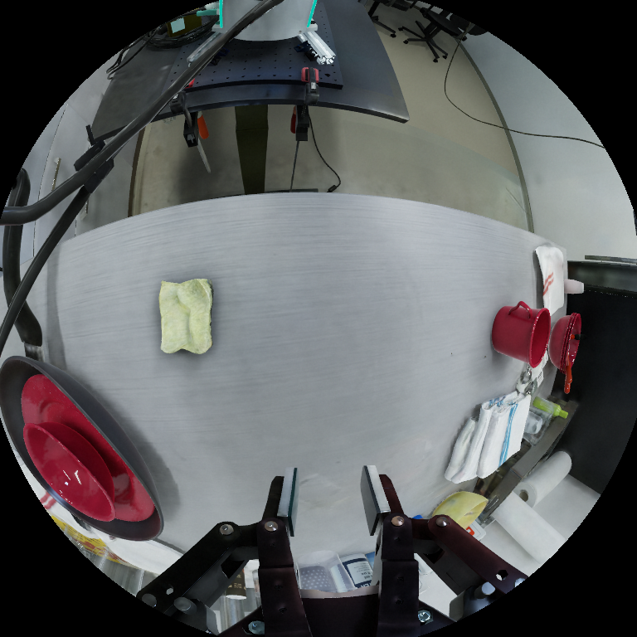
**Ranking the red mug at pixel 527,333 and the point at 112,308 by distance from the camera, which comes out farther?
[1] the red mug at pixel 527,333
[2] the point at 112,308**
[1]

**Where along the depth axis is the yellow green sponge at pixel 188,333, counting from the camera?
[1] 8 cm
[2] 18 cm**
[2]

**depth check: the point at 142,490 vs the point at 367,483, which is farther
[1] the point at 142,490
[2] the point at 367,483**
[1]

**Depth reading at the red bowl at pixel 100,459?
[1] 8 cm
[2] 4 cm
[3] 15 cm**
[3]

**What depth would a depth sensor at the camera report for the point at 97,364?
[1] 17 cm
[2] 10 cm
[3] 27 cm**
[1]

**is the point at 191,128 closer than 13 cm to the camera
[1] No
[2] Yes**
[1]

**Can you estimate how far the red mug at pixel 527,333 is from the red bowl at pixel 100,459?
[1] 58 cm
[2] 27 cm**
[1]

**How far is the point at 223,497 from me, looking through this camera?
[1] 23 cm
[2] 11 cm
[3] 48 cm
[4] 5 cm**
[1]

